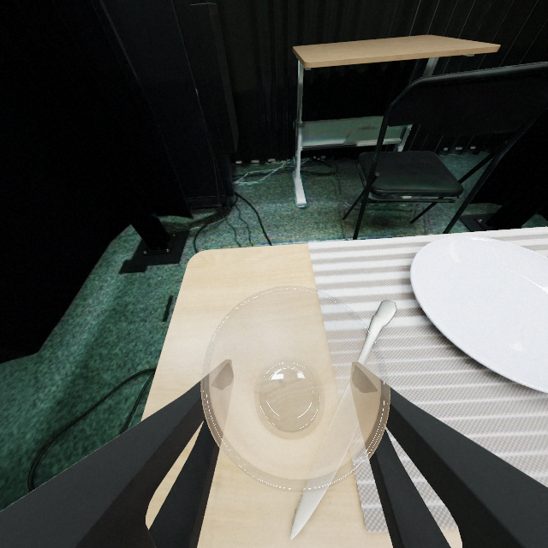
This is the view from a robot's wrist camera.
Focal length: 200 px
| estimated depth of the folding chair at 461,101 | 0.68 m |
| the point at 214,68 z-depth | 1.01 m |
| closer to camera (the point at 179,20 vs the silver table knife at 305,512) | the silver table knife at 305,512 |
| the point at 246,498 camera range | 0.16 m |
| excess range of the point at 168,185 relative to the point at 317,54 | 0.35 m |
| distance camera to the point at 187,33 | 0.91 m |
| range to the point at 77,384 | 0.89 m |
